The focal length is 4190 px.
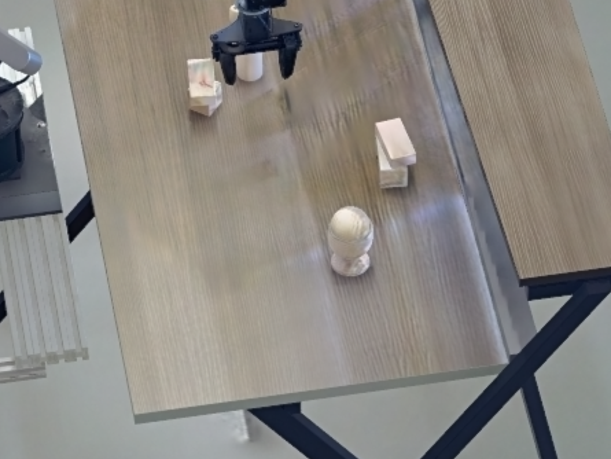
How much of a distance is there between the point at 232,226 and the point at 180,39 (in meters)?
0.301

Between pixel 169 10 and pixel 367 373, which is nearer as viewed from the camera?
pixel 367 373

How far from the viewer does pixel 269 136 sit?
4678 mm

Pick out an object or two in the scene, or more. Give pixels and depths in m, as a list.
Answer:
- egg cup (342, 259): 4.531 m
- arch block (389, 180): 4.612 m

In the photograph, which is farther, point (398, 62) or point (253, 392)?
point (398, 62)

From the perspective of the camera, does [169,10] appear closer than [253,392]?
No

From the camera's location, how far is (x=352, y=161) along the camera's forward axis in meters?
4.650

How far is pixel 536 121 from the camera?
4.507 metres

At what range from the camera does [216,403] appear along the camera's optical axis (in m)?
4.410

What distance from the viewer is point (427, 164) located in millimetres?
4646

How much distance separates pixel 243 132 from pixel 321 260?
21.4 centimetres

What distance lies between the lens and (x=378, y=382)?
4.430 meters

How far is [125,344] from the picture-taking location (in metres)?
4.468

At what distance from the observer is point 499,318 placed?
14.688ft

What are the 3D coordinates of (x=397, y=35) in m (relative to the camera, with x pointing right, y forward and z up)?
(0.105, 4.787, 0.222)

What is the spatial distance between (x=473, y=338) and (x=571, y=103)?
0.281 metres

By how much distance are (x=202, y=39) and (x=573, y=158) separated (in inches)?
21.01

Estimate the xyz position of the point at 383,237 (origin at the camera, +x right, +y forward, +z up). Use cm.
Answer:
(8.5, 457.1, -0.8)
